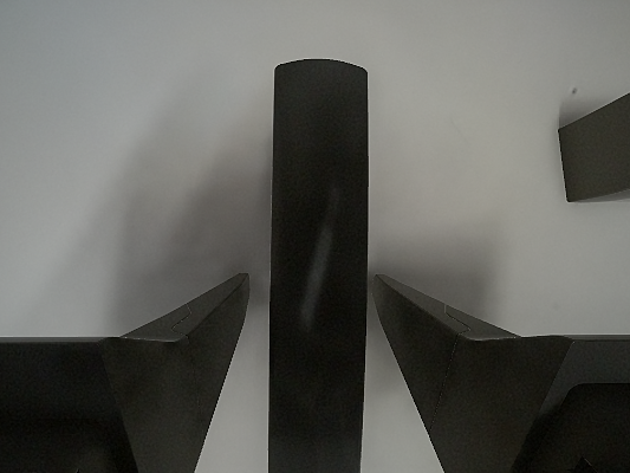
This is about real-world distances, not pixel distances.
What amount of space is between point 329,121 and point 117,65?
133 mm

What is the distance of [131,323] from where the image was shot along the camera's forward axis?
4.50 inches

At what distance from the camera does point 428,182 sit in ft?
0.422

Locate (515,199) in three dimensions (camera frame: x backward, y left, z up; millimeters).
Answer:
(-130, -104, 19)

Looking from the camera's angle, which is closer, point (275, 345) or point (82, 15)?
point (275, 345)

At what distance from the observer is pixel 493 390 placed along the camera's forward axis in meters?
0.053

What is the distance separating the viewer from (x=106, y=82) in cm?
12.4

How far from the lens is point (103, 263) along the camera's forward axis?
116 mm

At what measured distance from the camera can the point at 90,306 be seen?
11.4 cm

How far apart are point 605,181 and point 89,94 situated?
25.5 centimetres

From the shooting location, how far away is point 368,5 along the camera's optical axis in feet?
0.456

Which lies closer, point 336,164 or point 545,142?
point 336,164

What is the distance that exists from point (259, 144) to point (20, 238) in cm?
12.5

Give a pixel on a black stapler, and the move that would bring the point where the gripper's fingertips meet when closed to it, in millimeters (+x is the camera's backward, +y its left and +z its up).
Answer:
(330, 343), offset (39, -6, -10)

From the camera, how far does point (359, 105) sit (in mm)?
75

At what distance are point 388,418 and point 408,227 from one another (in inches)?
3.62

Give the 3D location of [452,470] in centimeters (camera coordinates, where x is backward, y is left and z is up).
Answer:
(-6.6, -3.6, -6.1)
